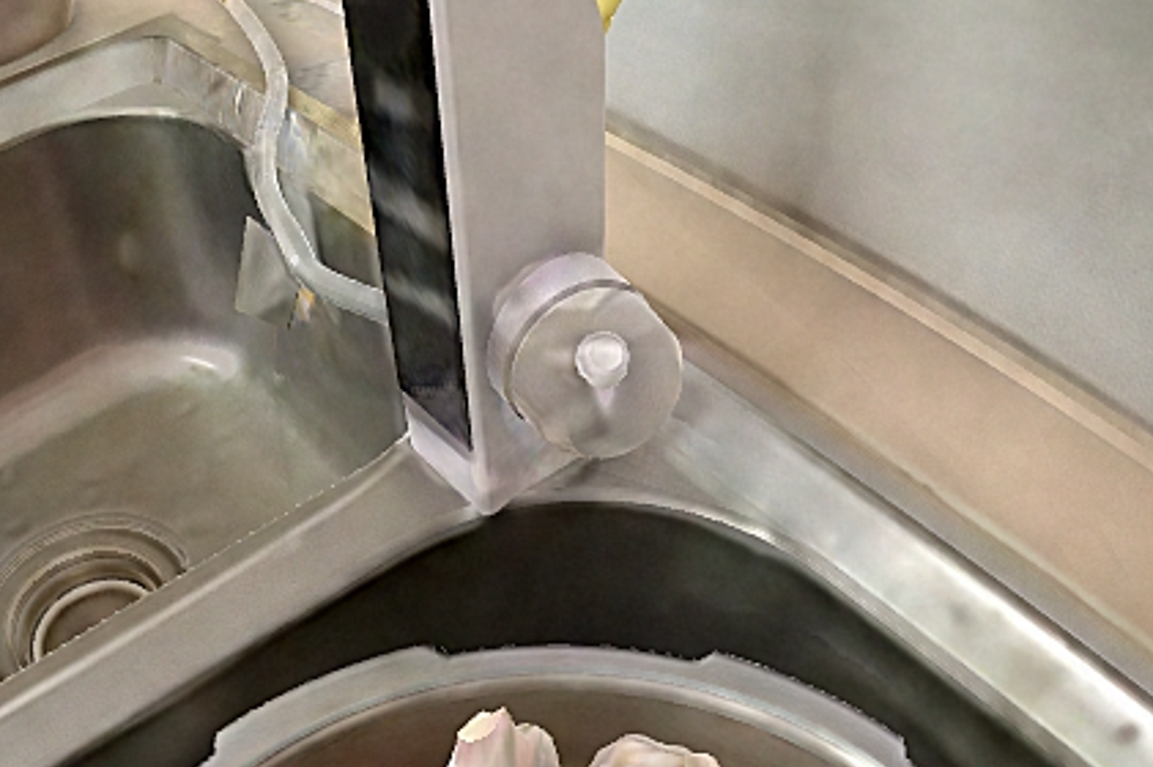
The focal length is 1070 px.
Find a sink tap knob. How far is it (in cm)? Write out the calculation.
Pixel: (568, 362)
Opposite edges: (514, 290), (657, 432)
Size in pixels = sqrt((657 - 514)**2 + (432 - 290)**2) = 202 px
Real size ~ 5.2 cm
Distance = focal length * real size / size in pixels = 1070 * 5.2 / 202 = 27.5 cm
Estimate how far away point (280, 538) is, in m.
0.314
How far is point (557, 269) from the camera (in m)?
0.271
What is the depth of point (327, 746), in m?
0.268
